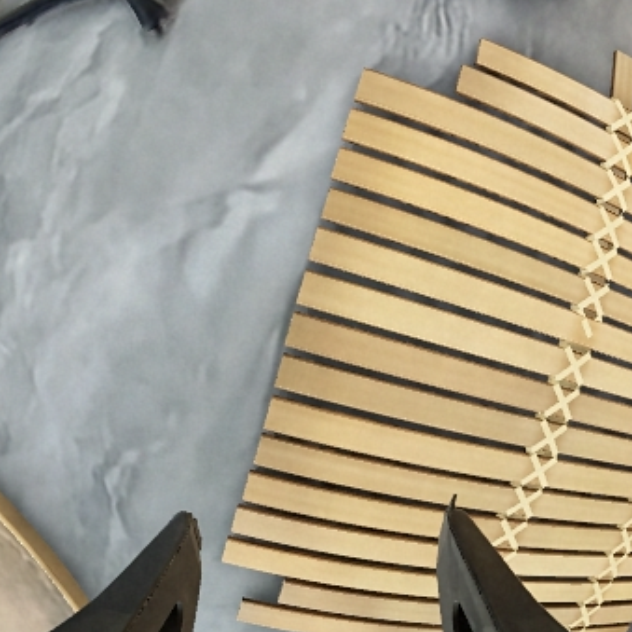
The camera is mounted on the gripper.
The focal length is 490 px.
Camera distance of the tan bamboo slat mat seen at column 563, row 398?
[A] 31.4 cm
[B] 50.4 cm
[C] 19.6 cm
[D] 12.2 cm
[C]
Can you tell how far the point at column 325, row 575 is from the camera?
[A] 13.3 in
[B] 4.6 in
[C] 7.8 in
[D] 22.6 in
[C]
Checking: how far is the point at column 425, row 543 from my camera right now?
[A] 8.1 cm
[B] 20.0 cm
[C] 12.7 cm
[B]
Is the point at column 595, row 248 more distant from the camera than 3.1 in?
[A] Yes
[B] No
[A]
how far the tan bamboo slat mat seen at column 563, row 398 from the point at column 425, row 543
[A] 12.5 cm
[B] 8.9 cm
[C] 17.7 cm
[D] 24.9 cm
[B]
